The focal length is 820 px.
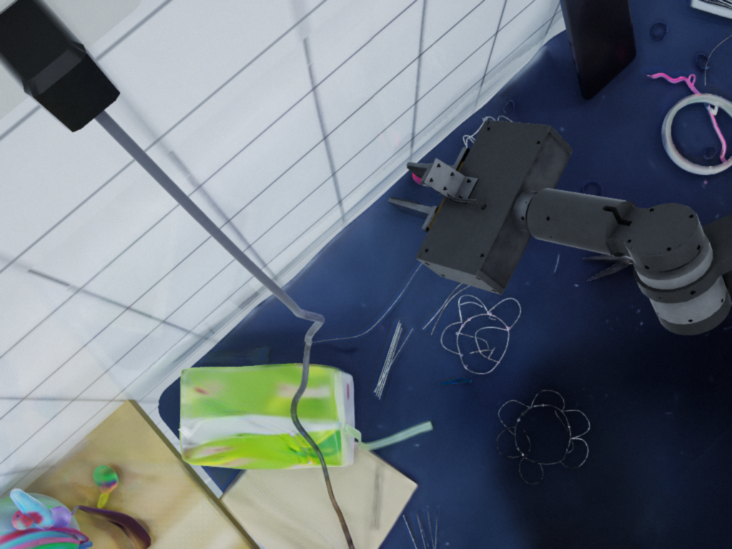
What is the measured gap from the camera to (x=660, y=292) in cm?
64.8

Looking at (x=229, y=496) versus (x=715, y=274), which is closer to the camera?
(x=715, y=274)

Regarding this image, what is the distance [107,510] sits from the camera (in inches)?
32.92

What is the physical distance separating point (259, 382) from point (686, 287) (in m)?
0.402

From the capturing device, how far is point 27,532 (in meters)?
0.749

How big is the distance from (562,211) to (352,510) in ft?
1.236

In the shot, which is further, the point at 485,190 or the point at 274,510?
the point at 274,510

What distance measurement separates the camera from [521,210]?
73.4 cm

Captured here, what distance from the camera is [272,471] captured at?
2.786 feet

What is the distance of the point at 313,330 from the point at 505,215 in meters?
0.243

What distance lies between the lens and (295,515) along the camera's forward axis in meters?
0.841

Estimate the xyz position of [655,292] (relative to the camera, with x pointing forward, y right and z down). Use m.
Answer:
(0.651, 0.230, 0.014)

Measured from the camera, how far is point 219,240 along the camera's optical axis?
1.252 feet

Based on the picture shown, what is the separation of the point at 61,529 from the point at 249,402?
20.9 centimetres

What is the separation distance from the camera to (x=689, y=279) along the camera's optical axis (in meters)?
0.636

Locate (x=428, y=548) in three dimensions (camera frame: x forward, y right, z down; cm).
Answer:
(83.4, 6.4, 27.9)

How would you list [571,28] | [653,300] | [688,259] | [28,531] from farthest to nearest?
1. [571,28]
2. [28,531]
3. [653,300]
4. [688,259]
